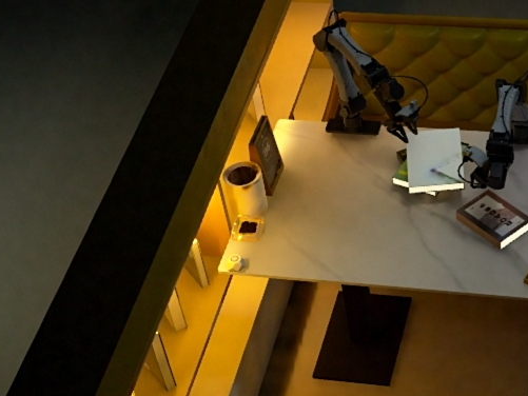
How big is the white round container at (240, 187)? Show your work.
Actual size ~ 18.6 cm
Opposite edges: (239, 162), (249, 215)
Size in pixels = sqrt((249 - 239)**2 + (215 - 162)**2) = 54 px
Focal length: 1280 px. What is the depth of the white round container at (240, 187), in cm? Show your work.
Depth = focal length * actual size / size in pixels = 1280 * 18.6 / 54 = 440.9 cm
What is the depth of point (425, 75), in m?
5.05
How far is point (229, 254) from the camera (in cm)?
431.5
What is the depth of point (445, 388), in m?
4.79
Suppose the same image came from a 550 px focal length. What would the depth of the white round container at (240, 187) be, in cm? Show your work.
Depth = focal length * actual size / size in pixels = 550 * 18.6 / 54 = 189.4 cm
